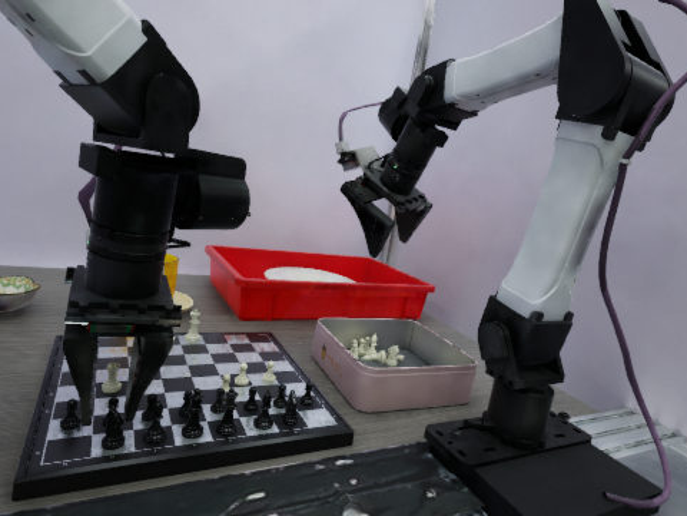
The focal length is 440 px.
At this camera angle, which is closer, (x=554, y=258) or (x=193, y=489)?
(x=193, y=489)

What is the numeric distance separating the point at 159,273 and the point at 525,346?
355mm

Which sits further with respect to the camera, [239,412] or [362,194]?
[362,194]

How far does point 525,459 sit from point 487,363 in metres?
0.100

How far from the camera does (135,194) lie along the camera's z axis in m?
0.342

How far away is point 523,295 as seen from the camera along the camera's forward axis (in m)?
0.449

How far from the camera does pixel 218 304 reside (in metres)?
0.857

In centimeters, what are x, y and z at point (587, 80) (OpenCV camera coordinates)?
(21.8, -15.8, 38.6)

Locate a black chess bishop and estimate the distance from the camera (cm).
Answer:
[155, 435], 39.6 cm

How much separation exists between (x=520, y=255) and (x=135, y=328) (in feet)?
1.224

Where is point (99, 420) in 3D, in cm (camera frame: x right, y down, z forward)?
(-22.2, 14.8, 41.7)

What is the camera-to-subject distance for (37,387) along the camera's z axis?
1.601 ft

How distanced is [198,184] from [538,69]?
364 mm

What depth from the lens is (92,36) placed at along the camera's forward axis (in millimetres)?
291

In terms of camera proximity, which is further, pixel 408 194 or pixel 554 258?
pixel 408 194

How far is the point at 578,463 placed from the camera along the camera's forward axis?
0.450m

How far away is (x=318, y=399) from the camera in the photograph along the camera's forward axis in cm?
51.8

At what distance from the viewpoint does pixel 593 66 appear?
38.2cm
